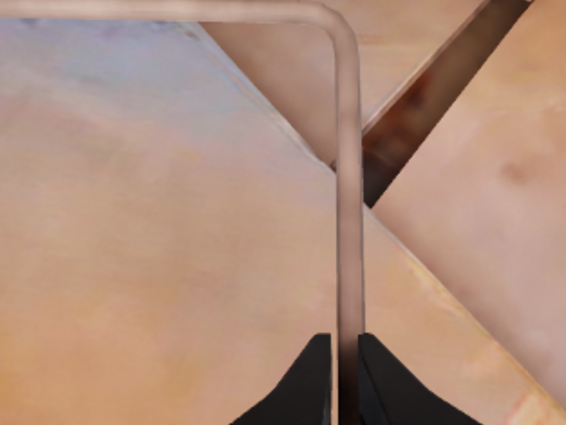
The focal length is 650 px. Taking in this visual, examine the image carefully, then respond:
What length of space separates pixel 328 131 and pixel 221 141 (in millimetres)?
46

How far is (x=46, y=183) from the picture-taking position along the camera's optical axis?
0.787ft

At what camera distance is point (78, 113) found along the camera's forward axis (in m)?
0.249

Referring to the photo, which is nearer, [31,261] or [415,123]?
[31,261]

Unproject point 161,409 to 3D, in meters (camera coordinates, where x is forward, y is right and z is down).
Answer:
(0.215, -0.039, 0.064)

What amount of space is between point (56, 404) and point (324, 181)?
11.8 centimetres

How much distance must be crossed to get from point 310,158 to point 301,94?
3.6 centimetres

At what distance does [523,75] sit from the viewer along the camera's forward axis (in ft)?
0.901

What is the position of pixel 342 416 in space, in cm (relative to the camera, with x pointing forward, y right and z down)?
(11.4, 1.0, 3.6)

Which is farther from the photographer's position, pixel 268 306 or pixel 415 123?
pixel 415 123

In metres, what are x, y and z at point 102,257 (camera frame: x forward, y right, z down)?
(0.231, -0.063, 0.016)

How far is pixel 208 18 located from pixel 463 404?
14.8cm

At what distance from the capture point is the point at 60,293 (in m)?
0.227

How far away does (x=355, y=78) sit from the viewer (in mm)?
131

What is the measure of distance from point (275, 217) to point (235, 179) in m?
0.021

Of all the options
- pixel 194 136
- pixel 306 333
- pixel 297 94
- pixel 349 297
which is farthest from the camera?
pixel 297 94

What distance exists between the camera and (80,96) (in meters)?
0.251

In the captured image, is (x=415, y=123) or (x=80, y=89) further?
(x=415, y=123)

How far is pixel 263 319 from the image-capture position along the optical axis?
22.4cm

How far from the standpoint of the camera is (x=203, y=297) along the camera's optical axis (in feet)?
0.743

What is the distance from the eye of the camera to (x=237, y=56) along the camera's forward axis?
0.274 metres

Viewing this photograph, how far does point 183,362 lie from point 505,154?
151 millimetres

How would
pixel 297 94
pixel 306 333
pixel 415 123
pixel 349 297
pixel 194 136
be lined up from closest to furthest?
pixel 349 297 → pixel 306 333 → pixel 194 136 → pixel 297 94 → pixel 415 123
